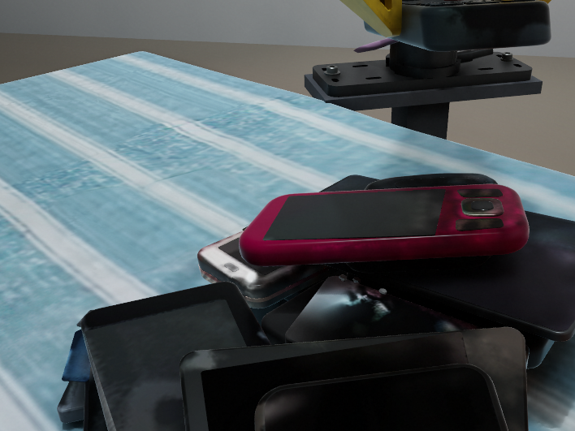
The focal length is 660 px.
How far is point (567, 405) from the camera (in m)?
0.26
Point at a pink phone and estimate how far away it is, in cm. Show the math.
Pixel: (378, 212)
Endpoints: (242, 232), (526, 217)
Apparent span = √((526 − 242)² + (232 − 217)²) = 284 px
Real span ≈ 11.2 cm
Depth = focal length × real span ÷ apparent span = 660 × 11.2 ÷ 284 = 26.0 cm
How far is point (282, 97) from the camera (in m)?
0.58
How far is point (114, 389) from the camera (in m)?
0.22
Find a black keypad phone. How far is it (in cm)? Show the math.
Pixel: (460, 28)
Endpoints: (401, 23), (550, 23)
Apparent span = 550 − 401 = 149 px
Real span ≈ 5.0 cm
Depth = focal length × real span ÷ apparent span = 660 × 5.0 ÷ 149 = 22.1 cm
